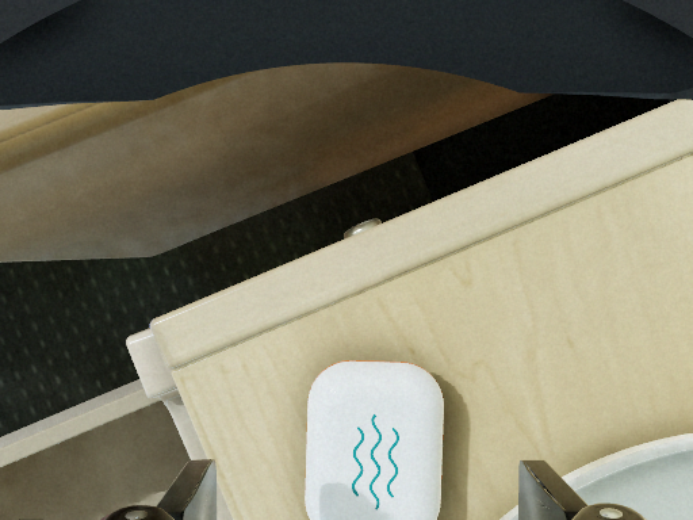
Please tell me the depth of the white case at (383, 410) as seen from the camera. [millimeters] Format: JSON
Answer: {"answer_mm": 214}
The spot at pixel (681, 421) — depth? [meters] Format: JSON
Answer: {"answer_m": 0.237}
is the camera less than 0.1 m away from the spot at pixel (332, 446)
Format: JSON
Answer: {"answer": false}
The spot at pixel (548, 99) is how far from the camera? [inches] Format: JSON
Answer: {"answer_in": 38.6}
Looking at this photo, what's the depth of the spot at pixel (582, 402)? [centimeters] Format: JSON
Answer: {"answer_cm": 23.7}
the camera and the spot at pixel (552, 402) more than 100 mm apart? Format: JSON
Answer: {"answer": true}
